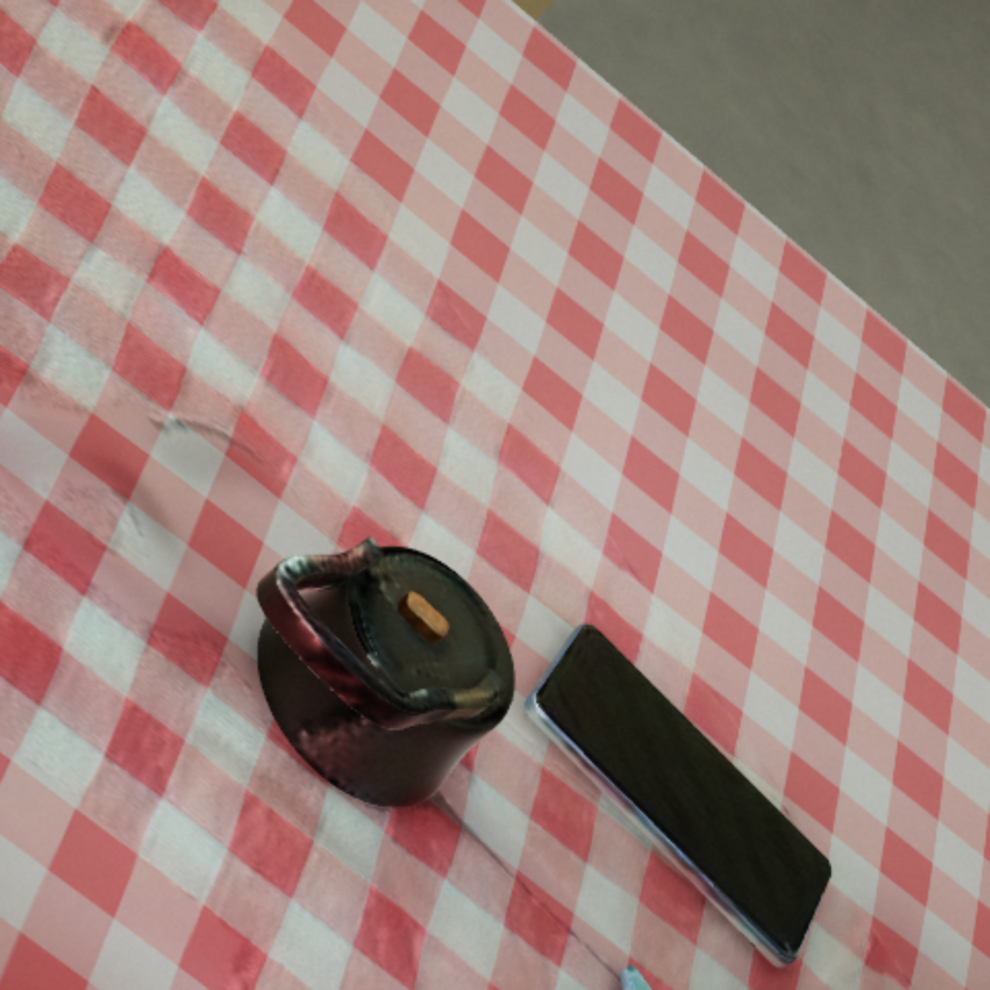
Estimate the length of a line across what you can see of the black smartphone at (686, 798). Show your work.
Physical size ~ 15.9 cm
Opposite edges: (550, 663), (810, 922)
Size in pixels = sqrt((810 - 550)**2 + (922 - 663)**2) = 367 px
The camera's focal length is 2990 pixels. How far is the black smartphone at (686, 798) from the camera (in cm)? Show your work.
Distance = focal length * physical size / size in pixels = 2990 * 15.9 / 367 = 129.5 cm
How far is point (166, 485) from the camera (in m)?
1.188
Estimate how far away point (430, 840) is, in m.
1.169
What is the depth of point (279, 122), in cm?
138.1
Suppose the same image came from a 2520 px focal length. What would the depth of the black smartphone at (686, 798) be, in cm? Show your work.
Distance = focal length * physical size / size in pixels = 2520 * 15.9 / 367 = 109.2 cm
